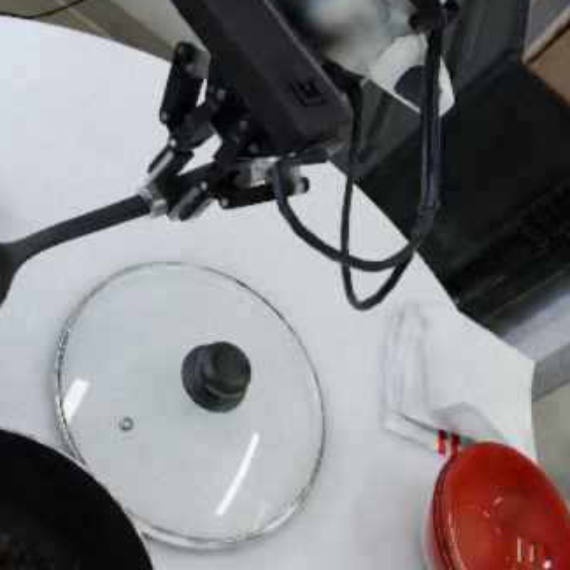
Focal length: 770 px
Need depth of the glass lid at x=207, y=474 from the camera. 60.5 cm
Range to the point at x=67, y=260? 66.1 cm
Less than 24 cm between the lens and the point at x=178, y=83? No
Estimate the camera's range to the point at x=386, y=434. 76.0 cm
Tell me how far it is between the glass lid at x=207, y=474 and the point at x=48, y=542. 12.6 cm
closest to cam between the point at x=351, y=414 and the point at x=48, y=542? The point at x=48, y=542
